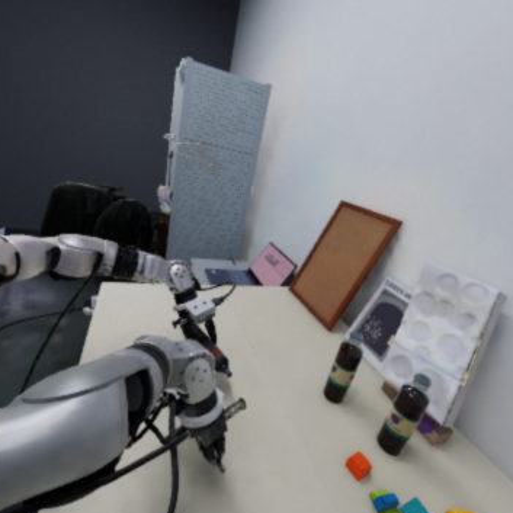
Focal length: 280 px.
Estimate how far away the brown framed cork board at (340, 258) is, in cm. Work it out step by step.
Actual size ≈ 41.9 cm
Edge pixels: (307, 309), (372, 210)
Size in the image = sqrt((372 - 307)^2 + (309 - 210)^2) = 118 px
Distance from the camera = focal length * actual size / size in the image = 280 * 41.9 / 118 = 99.4 cm
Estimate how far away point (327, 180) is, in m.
1.243
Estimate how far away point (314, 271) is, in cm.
108.7
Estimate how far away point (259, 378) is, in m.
0.667
